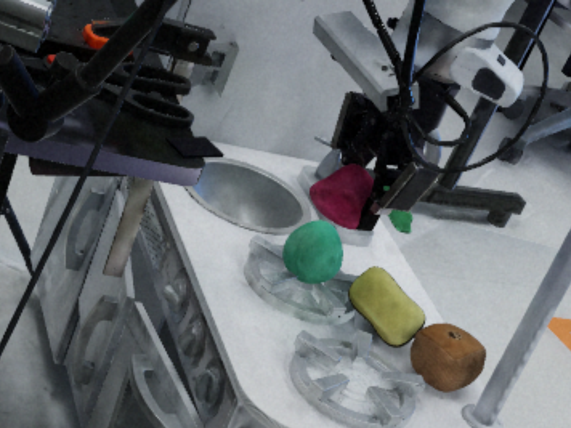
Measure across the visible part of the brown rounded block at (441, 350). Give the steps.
Real size: about 7.8 cm
Edge pixels: (420, 329), (473, 382)
Size in the image = sqrt((473 - 420)^2 + (382 - 329)^2) = 75 px
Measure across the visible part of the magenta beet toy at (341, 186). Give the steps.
Real size: about 6.2 cm
Edge pixels: (328, 219), (351, 163)
Size in the image = sqrt((351 - 328)^2 + (219 - 163)^2) = 61 px
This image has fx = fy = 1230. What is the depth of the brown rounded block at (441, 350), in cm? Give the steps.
Depth = focal length * real size / size in the image = 1230 * 7.8 / 75 = 127.9 cm
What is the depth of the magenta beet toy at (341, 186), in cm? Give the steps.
Depth = focal length * real size / size in the image = 1230 * 6.2 / 61 = 125.0 cm
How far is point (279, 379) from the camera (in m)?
1.182
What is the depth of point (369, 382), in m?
1.218
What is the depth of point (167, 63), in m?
1.476
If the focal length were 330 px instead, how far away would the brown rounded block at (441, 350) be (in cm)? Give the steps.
Depth = focal length * real size / size in the image = 330 * 7.8 / 75 = 34.3 cm
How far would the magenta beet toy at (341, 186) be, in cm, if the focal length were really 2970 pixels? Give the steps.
Depth = focal length * real size / size in the image = 2970 * 6.2 / 61 = 301.9 cm
